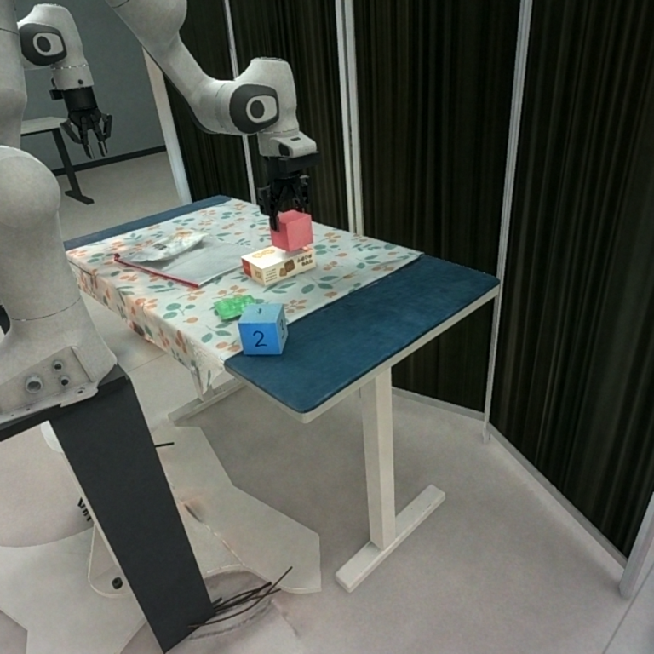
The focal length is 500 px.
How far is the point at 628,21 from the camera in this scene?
851 mm

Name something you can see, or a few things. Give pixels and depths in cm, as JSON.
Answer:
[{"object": "blue cube block", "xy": [259, 322], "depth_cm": 86.4}, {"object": "green flat packet", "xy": [226, 311], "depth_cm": 103.7}, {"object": "pink red cube block", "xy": [291, 226], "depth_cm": 110.5}, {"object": "white snack bag", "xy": [179, 244], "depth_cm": 134.1}]

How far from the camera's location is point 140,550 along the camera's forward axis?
1028 millimetres

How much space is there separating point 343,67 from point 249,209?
53.5 centimetres

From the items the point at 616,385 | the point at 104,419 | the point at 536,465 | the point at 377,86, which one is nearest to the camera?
the point at 104,419

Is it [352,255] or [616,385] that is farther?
[352,255]

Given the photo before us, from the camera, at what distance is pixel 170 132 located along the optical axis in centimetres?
210.0

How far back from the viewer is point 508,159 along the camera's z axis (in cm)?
121.7

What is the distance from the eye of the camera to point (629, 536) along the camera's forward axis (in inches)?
45.87

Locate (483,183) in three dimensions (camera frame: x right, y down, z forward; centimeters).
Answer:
(40.6, -37.2, 129.2)

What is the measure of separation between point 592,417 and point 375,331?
2.052 feet

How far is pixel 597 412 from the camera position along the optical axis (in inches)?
45.63

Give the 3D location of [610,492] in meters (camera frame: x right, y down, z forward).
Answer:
(0.677, 0.395, 1.186)

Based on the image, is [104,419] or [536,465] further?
[536,465]

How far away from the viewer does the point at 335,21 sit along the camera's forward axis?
4.318ft

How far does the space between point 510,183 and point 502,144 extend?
0.097 m

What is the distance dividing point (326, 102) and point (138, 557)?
1.269 metres

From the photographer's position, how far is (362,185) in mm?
1488
